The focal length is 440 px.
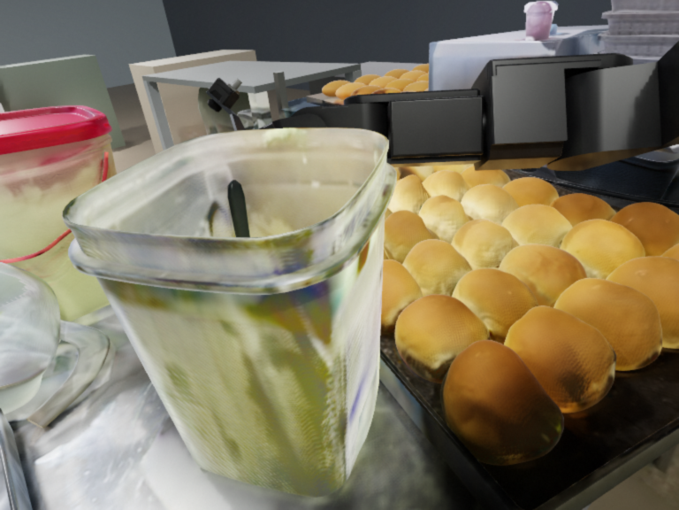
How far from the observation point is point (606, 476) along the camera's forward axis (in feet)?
0.926

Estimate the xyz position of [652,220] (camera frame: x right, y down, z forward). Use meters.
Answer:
(0.346, -0.039, 0.491)

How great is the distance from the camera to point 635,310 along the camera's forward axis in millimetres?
358

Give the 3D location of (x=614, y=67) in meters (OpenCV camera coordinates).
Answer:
(0.280, -0.190, 0.453)

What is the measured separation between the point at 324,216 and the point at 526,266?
0.721 feet

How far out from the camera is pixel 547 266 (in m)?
0.436

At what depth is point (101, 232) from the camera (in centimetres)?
21.0

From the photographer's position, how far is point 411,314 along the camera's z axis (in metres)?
0.395

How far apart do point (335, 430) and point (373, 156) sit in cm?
18.2

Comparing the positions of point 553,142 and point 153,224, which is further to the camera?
point 553,142

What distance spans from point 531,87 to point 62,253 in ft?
1.744

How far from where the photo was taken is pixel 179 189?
1.090 ft

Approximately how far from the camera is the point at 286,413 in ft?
0.837

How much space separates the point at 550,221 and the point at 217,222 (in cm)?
38.2

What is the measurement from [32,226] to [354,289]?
1.272 feet

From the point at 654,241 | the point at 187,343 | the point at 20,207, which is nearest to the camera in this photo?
the point at 187,343

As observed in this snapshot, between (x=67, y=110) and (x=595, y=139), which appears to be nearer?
(x=595, y=139)

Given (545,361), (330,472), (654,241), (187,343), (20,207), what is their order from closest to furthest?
(187,343), (330,472), (545,361), (20,207), (654,241)

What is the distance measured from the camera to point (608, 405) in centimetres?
35.1

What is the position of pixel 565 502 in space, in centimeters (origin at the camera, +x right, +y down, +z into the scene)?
(13.4, 14.6, 26.3)

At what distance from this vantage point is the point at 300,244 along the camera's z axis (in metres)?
0.194

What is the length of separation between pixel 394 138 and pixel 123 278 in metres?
0.344

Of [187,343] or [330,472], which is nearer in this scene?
[187,343]
